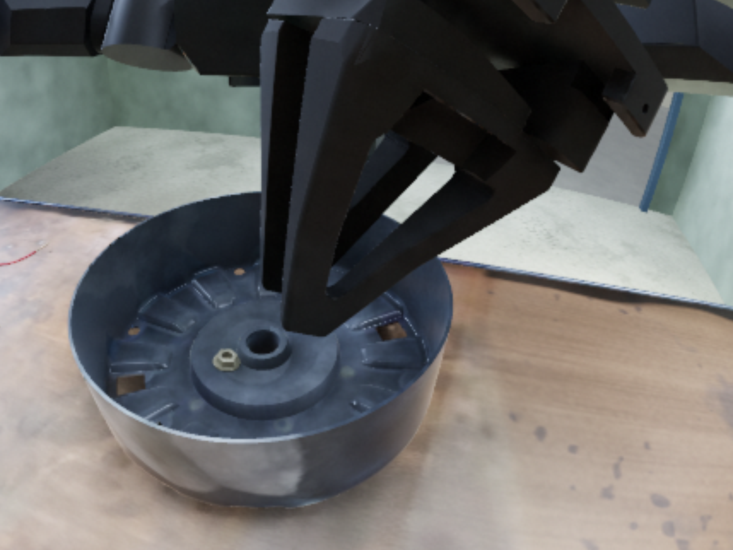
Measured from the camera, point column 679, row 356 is 0.217 metres away.
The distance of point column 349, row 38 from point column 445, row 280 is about 0.111 metres.
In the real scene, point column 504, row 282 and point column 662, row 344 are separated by 0.103 metres, point to point.
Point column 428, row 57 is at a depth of 0.076 metres.
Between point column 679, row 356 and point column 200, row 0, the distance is 0.499 metres.
